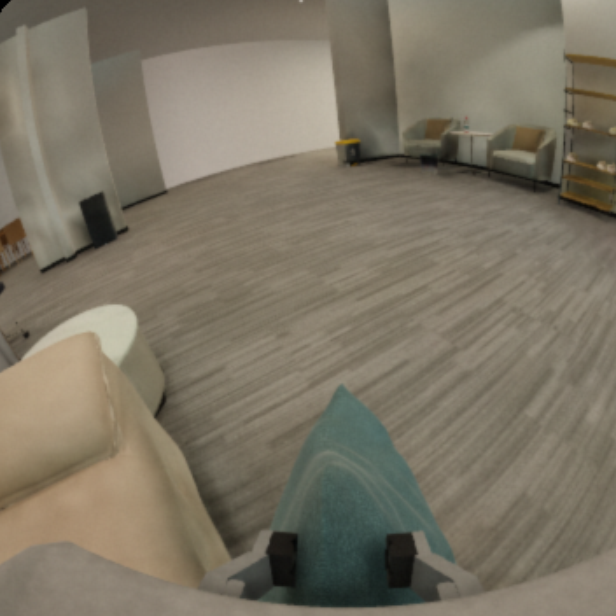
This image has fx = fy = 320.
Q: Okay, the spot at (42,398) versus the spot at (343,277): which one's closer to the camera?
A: spot at (42,398)
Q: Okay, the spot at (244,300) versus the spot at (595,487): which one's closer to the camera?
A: spot at (595,487)
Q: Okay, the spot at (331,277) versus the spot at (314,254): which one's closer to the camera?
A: spot at (331,277)
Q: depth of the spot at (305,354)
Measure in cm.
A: 118
